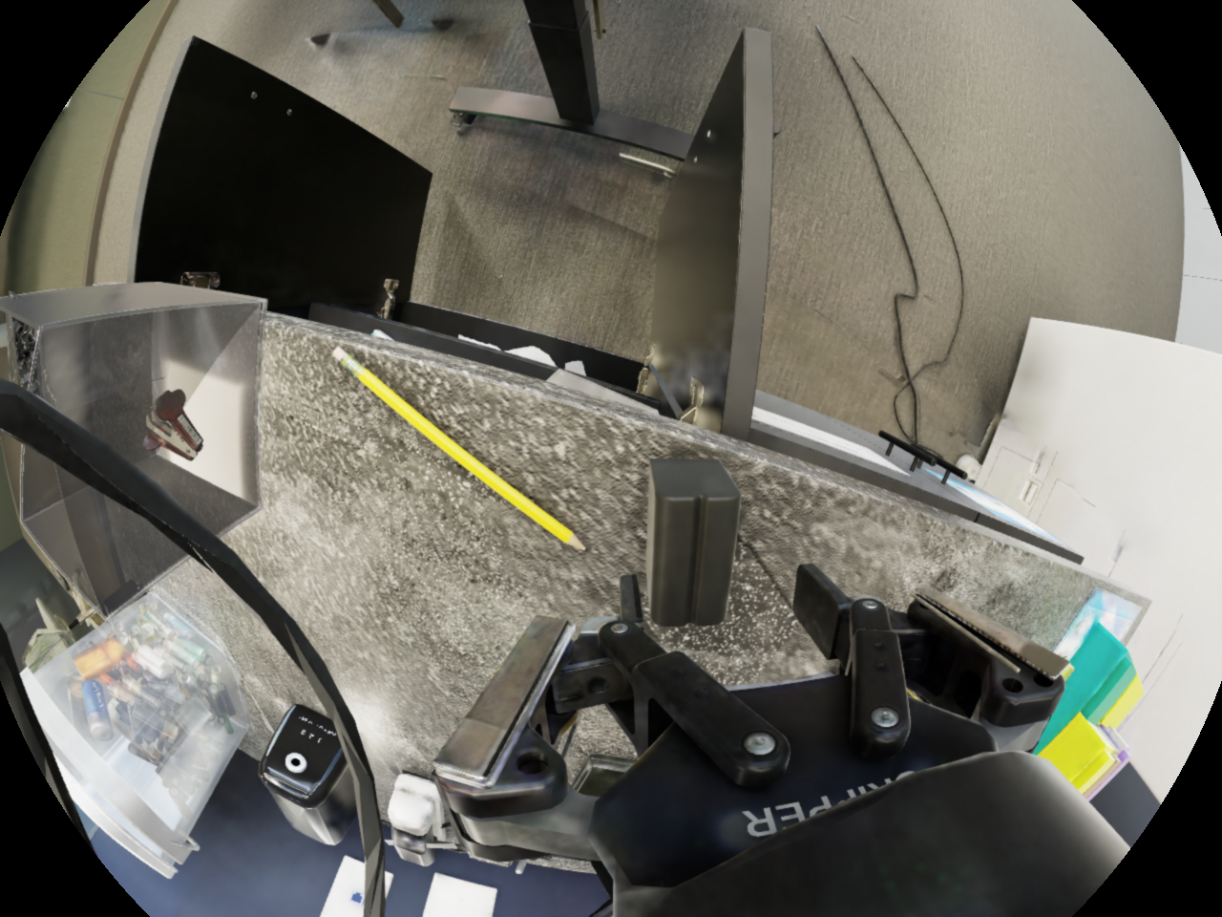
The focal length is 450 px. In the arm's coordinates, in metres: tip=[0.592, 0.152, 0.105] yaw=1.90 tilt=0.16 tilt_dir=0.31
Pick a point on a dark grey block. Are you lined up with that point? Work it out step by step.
Dark grey block: pixel (684, 510)
Going straight down, the gripper lands at: (705, 549)
Offset right in the image ≈ -0.009 m
Offset up in the image ≈ 0.019 m
Image right, in the arm's axes = (cos(yaw), sin(yaw)) = (cos(1.90), sin(1.90)) = (-0.323, 0.946)
Image up, in the arm's axes = (-sin(yaw), cos(yaw)) = (-0.946, -0.323)
Move = offset right * image right + offset up * image up = -0.009 * (-0.323, 0.946) + 0.019 * (-0.946, -0.323) = (-0.015, -0.015) m
New position = tip + move = (0.592, 0.152) + (-0.015, -0.015) = (0.577, 0.137) m
Distance to move = sqrt((-0.015)^2 + (-0.015)^2) = 0.021 m
Lined up (within 0.02 m)? 0.021 >= 0.02, so no
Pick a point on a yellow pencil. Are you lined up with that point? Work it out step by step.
Yellow pencil: pixel (460, 458)
Going straight down, the gripper lands at: (705, 549)
Offset right in the image ≈ -0.123 m
Offset up in the image ≈ 0.029 m
Image right, in the arm's axes = (cos(yaw), sin(yaw)) = (cos(1.90), sin(1.90)) = (-0.323, 0.946)
Image up, in the arm's axes = (-sin(yaw), cos(yaw)) = (-0.946, -0.323)
Move = offset right * image right + offset up * image up = -0.123 * (-0.323, 0.946) + 0.029 * (-0.946, -0.323) = (0.012, -0.126) m
New position = tip + move = (0.592, 0.152) + (0.012, -0.126) = (0.604, 0.026) m
Distance to move = sqrt(0.012^2 + (-0.126)^2) = 0.127 m
Lined up (within 0.02 m)? 0.127 >= 0.02, so no
